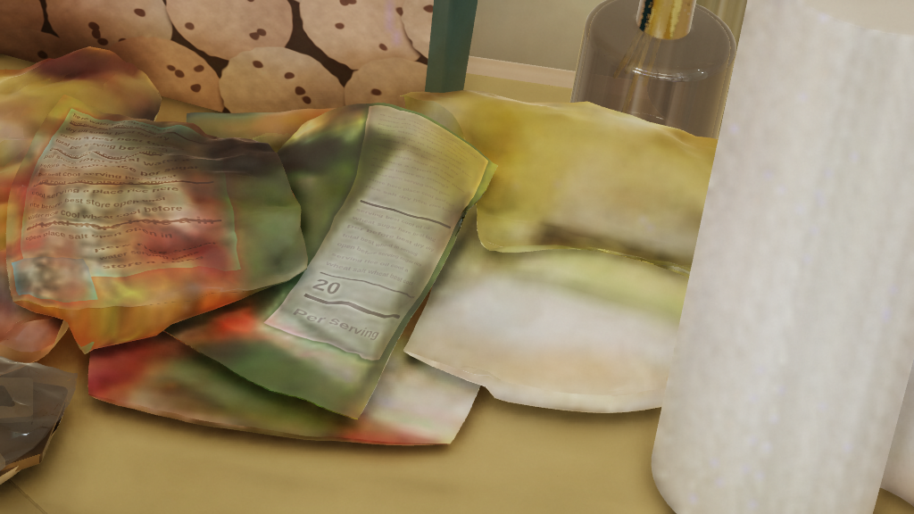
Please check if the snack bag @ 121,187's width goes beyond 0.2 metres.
no

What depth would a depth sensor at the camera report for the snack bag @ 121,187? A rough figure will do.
The snack bag @ 121,187 sits about 1.5 metres away.

